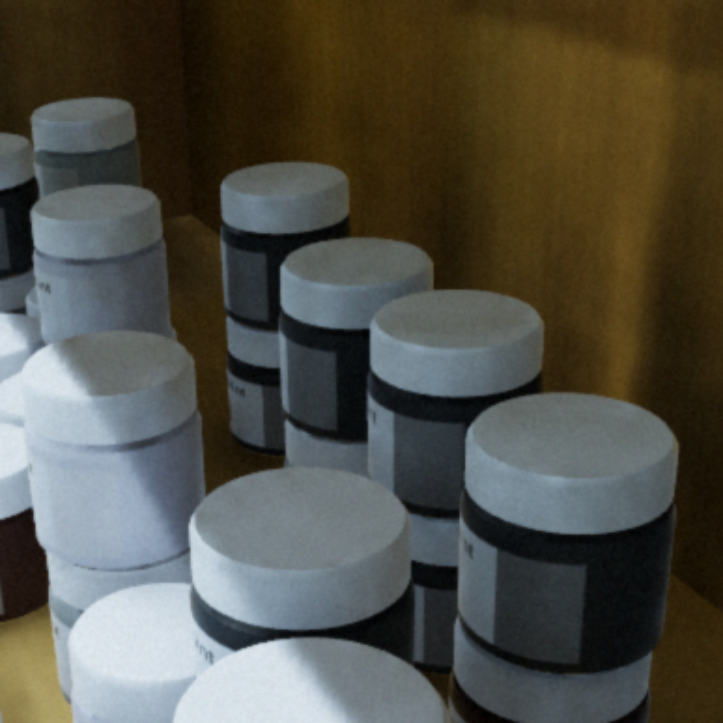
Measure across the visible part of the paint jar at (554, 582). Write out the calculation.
Physical span ≈ 4.7 cm
Edge pixels: (458, 577), (666, 588)
Span in pixels = √((666 - 458)² + (588 - 577)²) = 208 px
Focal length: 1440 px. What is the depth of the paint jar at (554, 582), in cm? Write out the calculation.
Distance = focal length × physical span / span in pixels = 1440 × 4.7 / 208 = 32.5 cm
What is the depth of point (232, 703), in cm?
24.5
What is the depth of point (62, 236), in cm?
49.9
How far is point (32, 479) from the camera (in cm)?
38.8
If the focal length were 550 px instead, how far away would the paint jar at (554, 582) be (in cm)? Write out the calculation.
Distance = focal length × physical span / span in pixels = 550 × 4.7 / 208 = 12.4 cm
